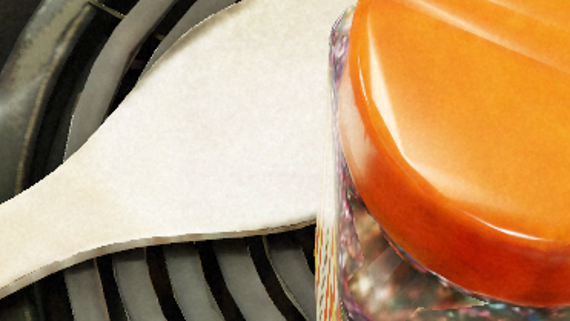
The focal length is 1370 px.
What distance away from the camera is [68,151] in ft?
1.10

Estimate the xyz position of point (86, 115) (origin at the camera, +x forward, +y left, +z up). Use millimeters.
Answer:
(338, 49, 11)

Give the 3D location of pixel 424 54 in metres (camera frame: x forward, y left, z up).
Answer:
(0.180, -0.018, 0.014)

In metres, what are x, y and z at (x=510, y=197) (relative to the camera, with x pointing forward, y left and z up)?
(0.172, -0.028, -0.005)

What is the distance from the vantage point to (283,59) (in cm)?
33.9

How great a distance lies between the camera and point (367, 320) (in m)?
0.20

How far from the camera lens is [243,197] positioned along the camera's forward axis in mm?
320

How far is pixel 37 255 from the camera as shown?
1.037 feet

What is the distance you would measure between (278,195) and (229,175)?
1.3cm

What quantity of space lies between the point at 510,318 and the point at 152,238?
13.6cm

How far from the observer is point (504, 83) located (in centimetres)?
17.8

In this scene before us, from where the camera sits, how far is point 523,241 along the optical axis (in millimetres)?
171

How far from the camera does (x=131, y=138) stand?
0.33 metres

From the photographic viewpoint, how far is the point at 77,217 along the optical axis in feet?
1.05
